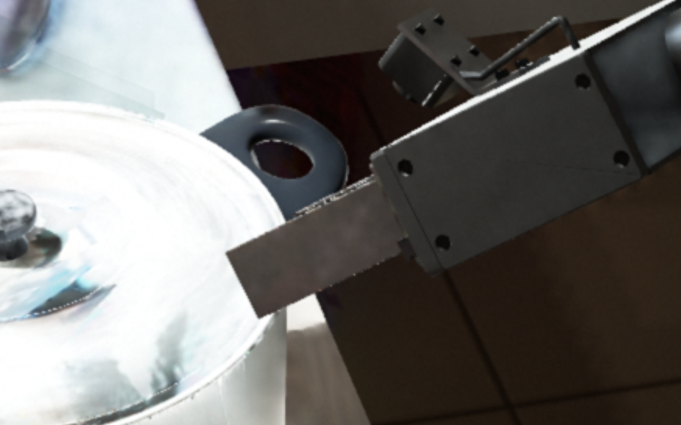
Which has more distance from the camera: the silver pot lid near (67, 293) or the spot at pixel (497, 83)?
silver pot lid near (67, 293)
What is the true 3D distance from the silver pot lid near (67, 293) to the spot at pixel (511, 165)? In feet, please.
1.3
Which is at a greater distance from the camera, the spot at pixel (515, 201) or the spot at pixel (106, 223)?
spot at pixel (106, 223)
What distance is the spot at pixel (511, 165) from the camera at? In feet, please.
4.7
How far away does the spot at pixel (275, 341) sit from the point where this was shot? In feet, please.
6.0
Of the spot at pixel (257, 229) and the spot at pixel (631, 117), which one is farther from the camera?
spot at pixel (257, 229)
